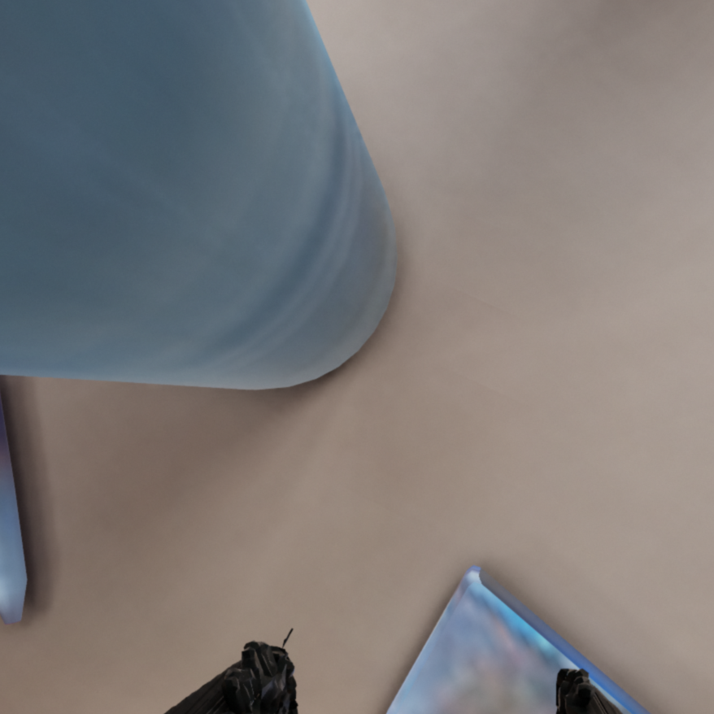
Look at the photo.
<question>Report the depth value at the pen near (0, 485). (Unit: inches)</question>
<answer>I'd estimate 8.6 inches.</answer>
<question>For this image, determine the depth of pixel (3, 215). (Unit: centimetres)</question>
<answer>Close to 6.3 centimetres.</answer>
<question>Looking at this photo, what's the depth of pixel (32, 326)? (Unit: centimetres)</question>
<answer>Close to 8.3 centimetres.</answer>
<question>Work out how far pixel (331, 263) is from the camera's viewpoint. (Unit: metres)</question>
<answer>I'd say 0.141 metres.</answer>
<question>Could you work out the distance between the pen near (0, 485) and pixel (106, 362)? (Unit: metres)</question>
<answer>It's about 0.134 metres.</answer>
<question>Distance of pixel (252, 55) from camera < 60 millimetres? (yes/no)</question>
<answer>no</answer>
